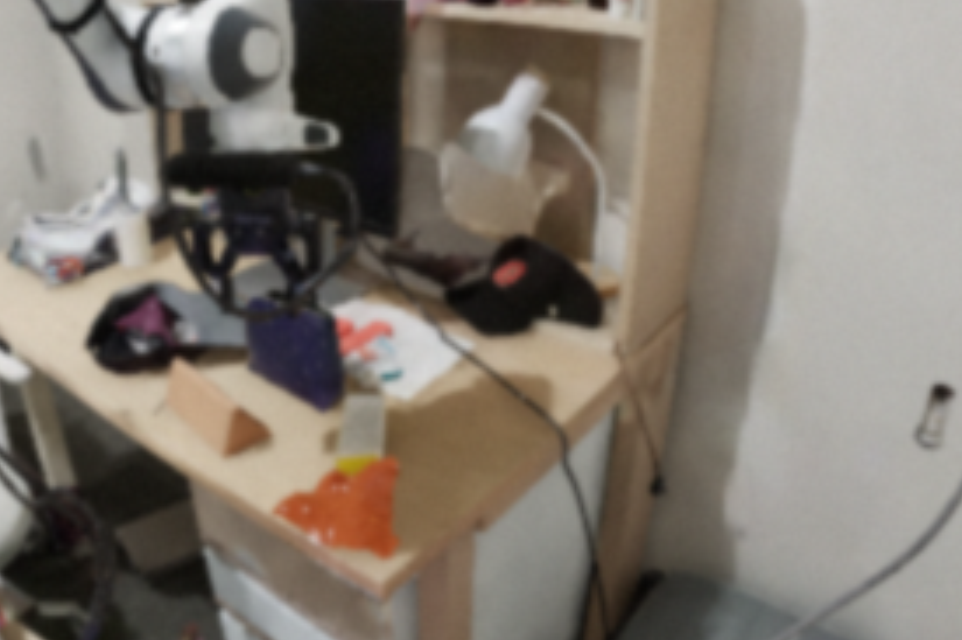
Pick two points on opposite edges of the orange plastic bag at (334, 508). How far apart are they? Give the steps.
True size ≈ 12.7 cm
Endpoints: (273, 508), (391, 508)
Size in the image = 391 − 273 = 118 px
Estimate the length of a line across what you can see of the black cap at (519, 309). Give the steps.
True size ≈ 16.9 cm
Endpoints: (492, 338), (569, 260)
Size in the image = √((569 − 492)² + (338 − 260)²) = 110 px
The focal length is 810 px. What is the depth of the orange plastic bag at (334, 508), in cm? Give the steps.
Depth = focal length × true size ÷ size in the image = 810 × 12.7 ÷ 118 = 87.2 cm
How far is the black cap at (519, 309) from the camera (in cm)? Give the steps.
Depth = focal length × true size ÷ size in the image = 810 × 16.9 ÷ 110 = 124.4 cm
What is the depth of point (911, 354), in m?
1.138
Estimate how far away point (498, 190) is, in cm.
149.2
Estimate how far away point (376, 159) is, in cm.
114.6
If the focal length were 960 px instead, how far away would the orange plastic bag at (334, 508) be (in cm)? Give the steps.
Depth = focal length × true size ÷ size in the image = 960 × 12.7 ÷ 118 = 103.3 cm
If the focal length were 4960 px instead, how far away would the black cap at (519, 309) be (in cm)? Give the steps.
Depth = focal length × true size ÷ size in the image = 4960 × 16.9 ÷ 110 = 762.0 cm
